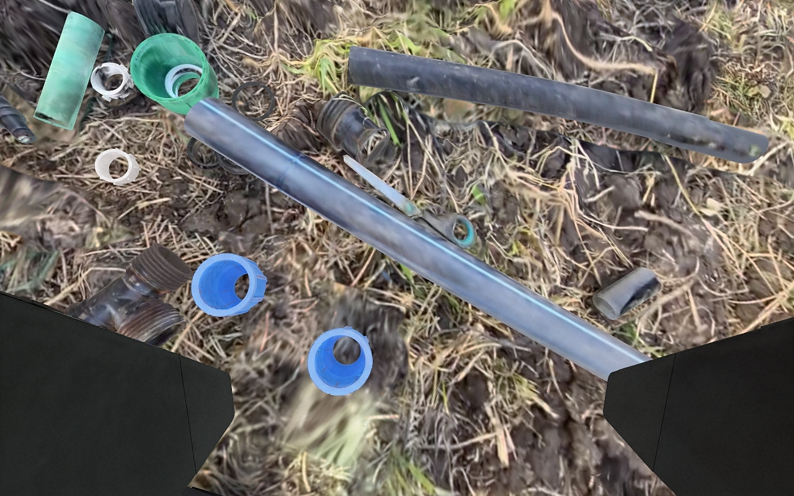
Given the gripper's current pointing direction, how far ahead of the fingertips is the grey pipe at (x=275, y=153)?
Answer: Something like 12.1 cm.
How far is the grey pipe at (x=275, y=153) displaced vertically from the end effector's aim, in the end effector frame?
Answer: You need 6.2 cm up.
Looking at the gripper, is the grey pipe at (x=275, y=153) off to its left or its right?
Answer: It's left for the grey pipe at (x=275, y=153).
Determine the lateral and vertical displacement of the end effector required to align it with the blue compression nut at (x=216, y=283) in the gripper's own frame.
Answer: To center the blue compression nut at (x=216, y=283) on the tool axis, the gripper moves 17.5 cm to the left and 4.4 cm down.
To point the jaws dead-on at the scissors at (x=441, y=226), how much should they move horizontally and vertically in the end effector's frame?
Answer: About 4.3 cm to the right and 0.4 cm up.
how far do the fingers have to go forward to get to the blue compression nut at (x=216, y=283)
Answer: Still 21.3 cm.
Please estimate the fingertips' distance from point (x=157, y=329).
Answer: Estimated at 28.3 cm.
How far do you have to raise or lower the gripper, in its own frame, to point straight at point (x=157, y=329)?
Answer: The up/down move of the end effector in its own frame that lines it up with point (x=157, y=329) is 7.4 cm down.
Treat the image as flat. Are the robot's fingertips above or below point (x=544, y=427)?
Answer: The robot's fingertips appear above point (x=544, y=427) in the image.
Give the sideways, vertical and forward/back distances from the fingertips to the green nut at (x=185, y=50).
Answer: It needs 21.9 cm to the left, 18.2 cm up and 27.4 cm forward.
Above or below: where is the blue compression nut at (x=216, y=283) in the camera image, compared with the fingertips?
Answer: In the camera image, the blue compression nut at (x=216, y=283) is above the fingertips.
